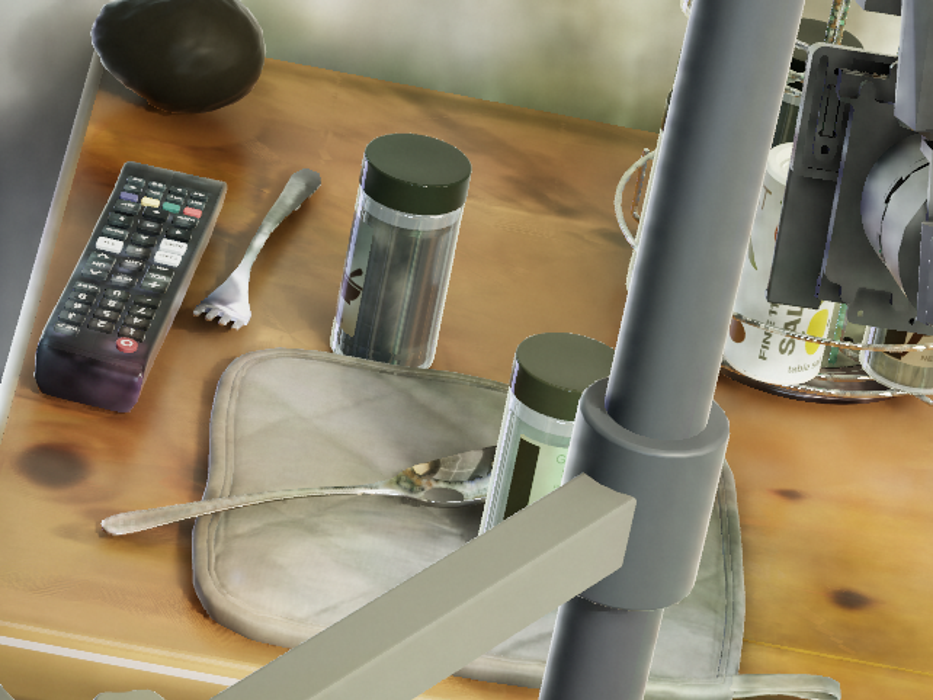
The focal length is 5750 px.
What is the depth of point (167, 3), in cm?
246.3
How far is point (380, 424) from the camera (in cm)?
227.9
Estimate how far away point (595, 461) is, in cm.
162.9
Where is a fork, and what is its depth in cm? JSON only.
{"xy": [291, 199], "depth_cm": 243.5}
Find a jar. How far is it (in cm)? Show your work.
Location: (403, 296)
Opposite edges: (343, 268), (447, 287)
Size in pixels = sqrt((447 - 343)^2 + (287 - 268)^2) = 106 px
Real size: about 4.3 cm
Depth = focal length * real size / size in pixels = 5750 * 4.3 / 106 = 233.3 cm
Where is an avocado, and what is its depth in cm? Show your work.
Location: (134, 47)
Opposite edges: (98, 56), (265, 56)
Size in pixels = 265 - 98 = 167 px
Real size: about 7.2 cm
Depth = focal length * real size / size in pixels = 5750 * 7.2 / 167 = 247.9 cm
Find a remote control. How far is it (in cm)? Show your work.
Location: (122, 269)
Opposite edges: (78, 262), (179, 307)
Size in pixels = sqrt((179 - 78)^2 + (307 - 262)^2) = 111 px
Real size: about 4.4 cm
Depth = focal length * real size / size in pixels = 5750 * 4.4 / 111 = 227.9 cm
